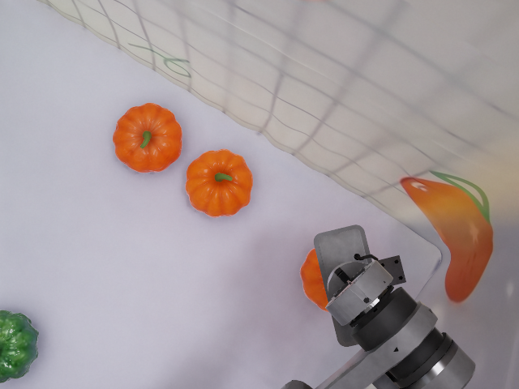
the orange pumpkin seen at (144, 128) physical width	3.3 inches.
camera-to-orange pumpkin seen at (144, 128) distance	31.7 inches.
